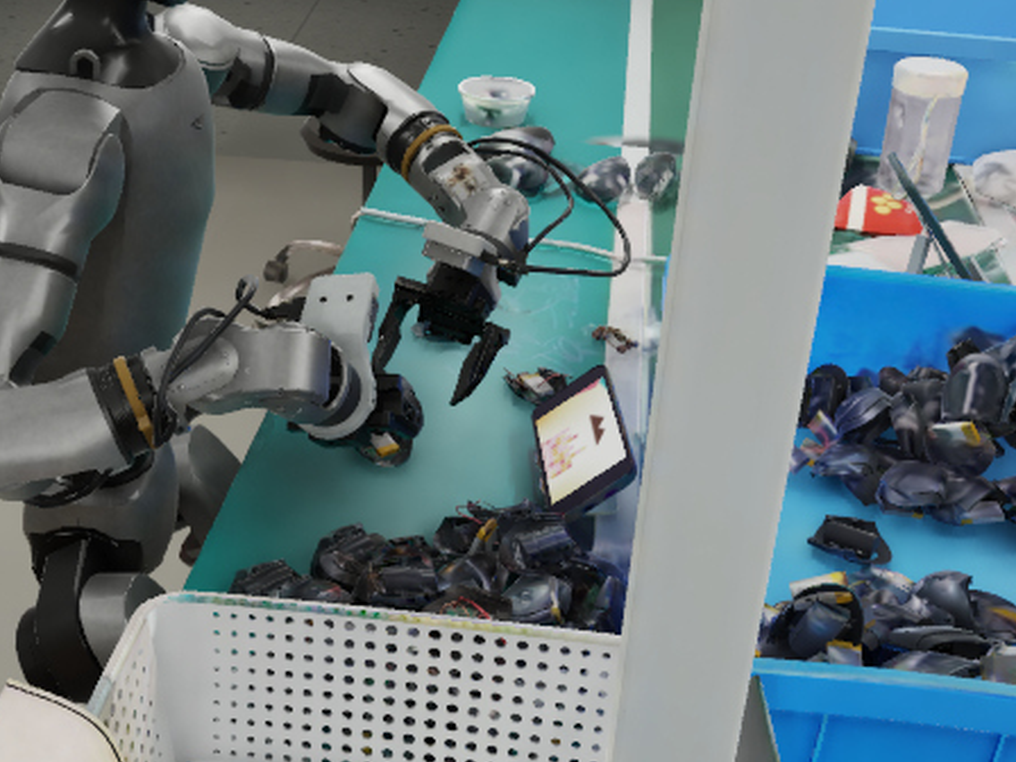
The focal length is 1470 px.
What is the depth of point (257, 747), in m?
0.927
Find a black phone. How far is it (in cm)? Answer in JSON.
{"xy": [572, 456], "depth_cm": 119.6}
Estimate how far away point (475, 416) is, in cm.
133.5
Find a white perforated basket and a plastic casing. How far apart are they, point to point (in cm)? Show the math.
White perforated basket: pixel (164, 672), depth ~ 89.7 cm
Plastic casing: pixel (847, 461), depth ~ 122.7 cm
Offset in the image plane ~ 52.8 cm
Depth offset = 122.7 - 89.7 = 33.0 cm
Straight-line distance = sqrt(offset in the image plane**2 + depth offset**2) = sqrt(52.8**2 + 33.0**2) = 62.3 cm
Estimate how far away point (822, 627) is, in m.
0.903
